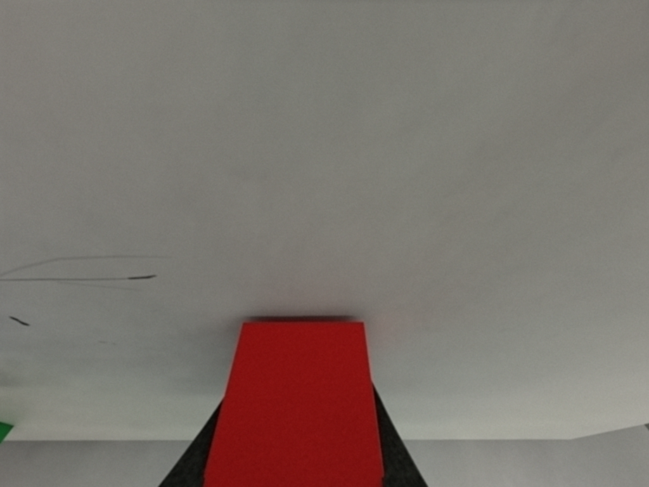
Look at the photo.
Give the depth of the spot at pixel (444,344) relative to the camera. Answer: 12.0 centimeters
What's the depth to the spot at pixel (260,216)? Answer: 6.4 centimeters
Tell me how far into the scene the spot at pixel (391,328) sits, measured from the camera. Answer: 10.8 centimeters
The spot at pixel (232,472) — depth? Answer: 6.2 centimeters
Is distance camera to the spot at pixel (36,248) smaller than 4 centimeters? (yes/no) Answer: no
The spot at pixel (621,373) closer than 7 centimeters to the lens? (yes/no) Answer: no
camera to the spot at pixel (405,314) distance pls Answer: 9.9 centimeters
